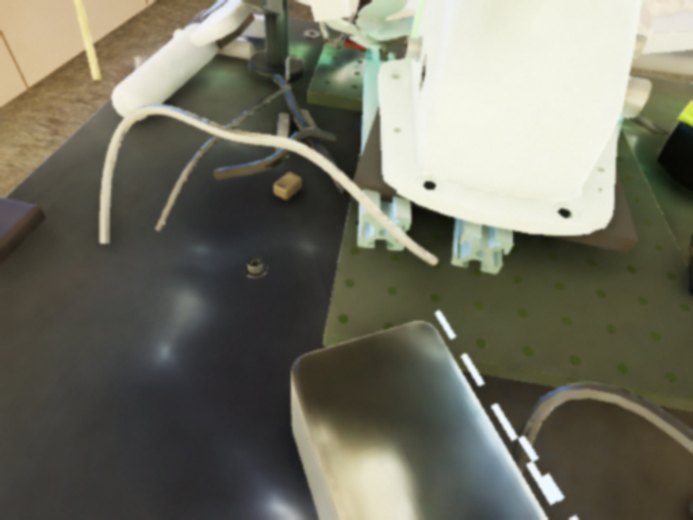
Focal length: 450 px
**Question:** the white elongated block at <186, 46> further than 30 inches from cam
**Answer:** no

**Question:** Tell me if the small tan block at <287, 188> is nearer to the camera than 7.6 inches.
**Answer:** no

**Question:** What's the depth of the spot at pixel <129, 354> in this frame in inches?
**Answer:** 9.3

